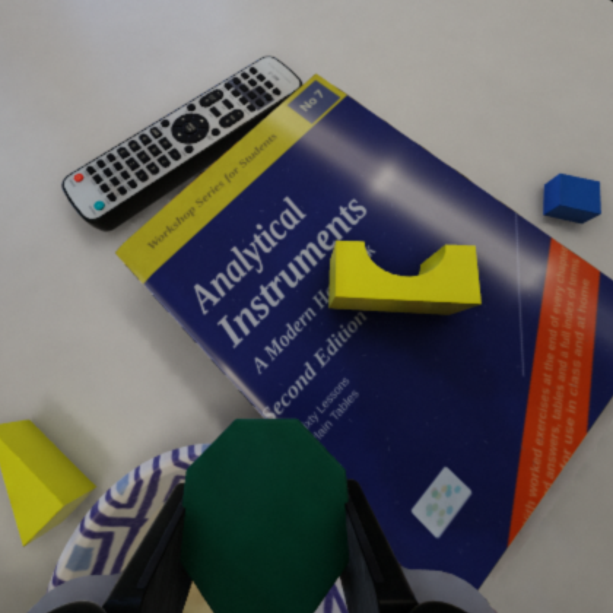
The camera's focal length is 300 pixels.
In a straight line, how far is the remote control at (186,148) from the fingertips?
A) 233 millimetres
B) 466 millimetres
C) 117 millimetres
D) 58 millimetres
A)
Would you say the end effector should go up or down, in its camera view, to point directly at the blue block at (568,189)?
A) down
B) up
B)
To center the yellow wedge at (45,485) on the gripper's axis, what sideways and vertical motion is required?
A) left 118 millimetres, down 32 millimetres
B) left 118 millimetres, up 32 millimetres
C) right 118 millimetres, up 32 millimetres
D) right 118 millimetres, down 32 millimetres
A)
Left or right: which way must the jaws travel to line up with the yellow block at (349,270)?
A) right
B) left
A)
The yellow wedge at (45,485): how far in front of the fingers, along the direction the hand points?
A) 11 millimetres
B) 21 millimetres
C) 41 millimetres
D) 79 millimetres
D)
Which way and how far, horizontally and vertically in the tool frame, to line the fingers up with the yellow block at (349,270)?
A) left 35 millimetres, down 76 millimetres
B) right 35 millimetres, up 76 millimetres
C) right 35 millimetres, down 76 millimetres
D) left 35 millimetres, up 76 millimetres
B)
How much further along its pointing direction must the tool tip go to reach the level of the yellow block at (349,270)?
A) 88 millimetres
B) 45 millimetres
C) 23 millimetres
B)
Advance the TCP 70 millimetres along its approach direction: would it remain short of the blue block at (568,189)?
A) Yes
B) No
A)
